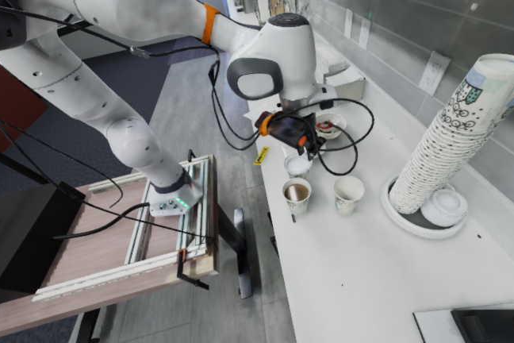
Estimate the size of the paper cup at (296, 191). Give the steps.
Actual size: about 11.8 cm
Edge pixels: (290, 178), (306, 210)
Size in the image = sqrt((306 - 290)^2 + (210 - 178)^2) = 36 px
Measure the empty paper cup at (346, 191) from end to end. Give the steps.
Actual size: about 11.4 cm
Edge pixels: (335, 207), (356, 178)
Size in the image = sqrt((356 - 335)^2 + (207 - 178)^2) = 36 px
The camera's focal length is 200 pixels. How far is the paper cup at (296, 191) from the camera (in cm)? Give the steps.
Depth = focal length * actual size / size in the image = 200 * 11.8 / 36 = 65.6 cm
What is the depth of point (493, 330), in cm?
41.0
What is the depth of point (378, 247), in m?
0.563
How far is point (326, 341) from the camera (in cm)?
45.1
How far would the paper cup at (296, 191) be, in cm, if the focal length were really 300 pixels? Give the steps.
Depth = focal length * actual size / size in the image = 300 * 11.8 / 36 = 98.3 cm
